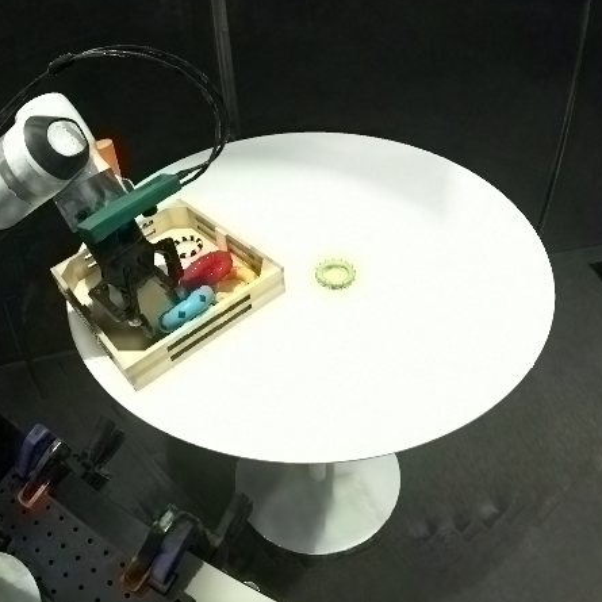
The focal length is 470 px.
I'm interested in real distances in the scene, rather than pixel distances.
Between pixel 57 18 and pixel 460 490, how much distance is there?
2.087m

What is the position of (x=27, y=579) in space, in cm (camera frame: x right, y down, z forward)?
(-27.8, 27.8, 35.7)

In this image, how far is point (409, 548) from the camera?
1.388 m

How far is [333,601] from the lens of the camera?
1273 mm

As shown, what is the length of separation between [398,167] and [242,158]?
0.366m

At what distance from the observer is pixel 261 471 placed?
161.3 centimetres

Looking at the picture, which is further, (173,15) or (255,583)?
(255,583)

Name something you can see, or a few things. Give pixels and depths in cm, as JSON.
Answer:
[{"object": "big blue ring", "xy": [175, 314], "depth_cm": 61.7}]

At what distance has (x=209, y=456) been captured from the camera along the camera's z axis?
1.676m

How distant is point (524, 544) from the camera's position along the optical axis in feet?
4.429

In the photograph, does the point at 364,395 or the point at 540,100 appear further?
the point at 540,100

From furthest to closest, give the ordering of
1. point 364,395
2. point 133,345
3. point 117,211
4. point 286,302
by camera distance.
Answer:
point 286,302
point 133,345
point 364,395
point 117,211

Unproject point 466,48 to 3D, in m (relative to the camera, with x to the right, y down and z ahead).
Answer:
(0.622, -0.965, 1.527)

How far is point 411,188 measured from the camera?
3.160 ft

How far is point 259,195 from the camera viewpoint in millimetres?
955

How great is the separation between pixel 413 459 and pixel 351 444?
1.214 meters

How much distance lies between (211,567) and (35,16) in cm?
153.0

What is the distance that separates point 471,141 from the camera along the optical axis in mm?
1826
